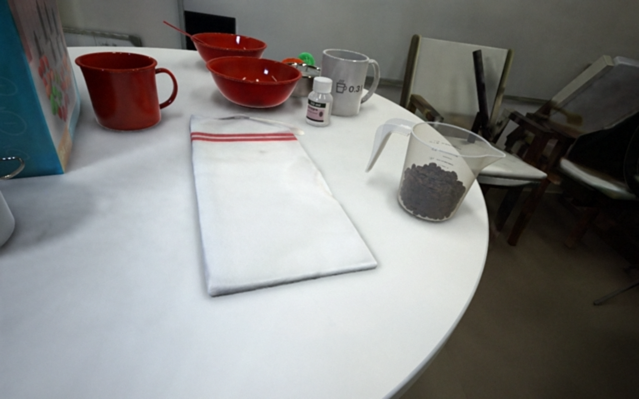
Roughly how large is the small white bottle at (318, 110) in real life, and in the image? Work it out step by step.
True size ≈ 5.2 cm
Edges: (316, 125), (321, 92)
Apparent size = √((321 − 316)² + (125 − 92)²) = 33 px
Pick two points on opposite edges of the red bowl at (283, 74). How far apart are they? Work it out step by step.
True size ≈ 13.3 cm
Edges: (212, 77), (294, 87)
Apparent size = √((294 − 212)² + (87 − 77)²) = 83 px
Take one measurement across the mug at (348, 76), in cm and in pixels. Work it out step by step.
True size ≈ 12.3 cm
Edges: (344, 116), (352, 51)
Apparent size = √((352 − 344)² + (116 − 51)²) = 65 px
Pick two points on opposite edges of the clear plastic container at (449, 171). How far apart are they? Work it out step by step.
True size ≈ 11.2 cm
Edges: (386, 121), (467, 192)
Apparent size = √((467 − 386)² + (192 − 121)²) = 108 px
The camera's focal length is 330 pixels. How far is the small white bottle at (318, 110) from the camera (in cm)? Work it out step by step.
Distance from the camera = focal length × true size ÷ apparent size = 330 × 5.2 ÷ 33 = 52.0 cm
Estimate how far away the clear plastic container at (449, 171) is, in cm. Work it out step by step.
Distance from the camera = focal length × true size ÷ apparent size = 330 × 11.2 ÷ 108 = 34.2 cm
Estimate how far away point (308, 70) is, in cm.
66.7
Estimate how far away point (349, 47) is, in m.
1.488
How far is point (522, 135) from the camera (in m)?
1.557
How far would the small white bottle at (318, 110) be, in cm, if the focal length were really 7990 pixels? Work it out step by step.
Distance from the camera = focal length × true size ÷ apparent size = 7990 × 5.2 ÷ 33 = 1259.0 cm
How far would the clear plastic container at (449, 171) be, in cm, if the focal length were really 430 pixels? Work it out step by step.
Distance from the camera = focal length × true size ÷ apparent size = 430 × 11.2 ÷ 108 = 44.6 cm
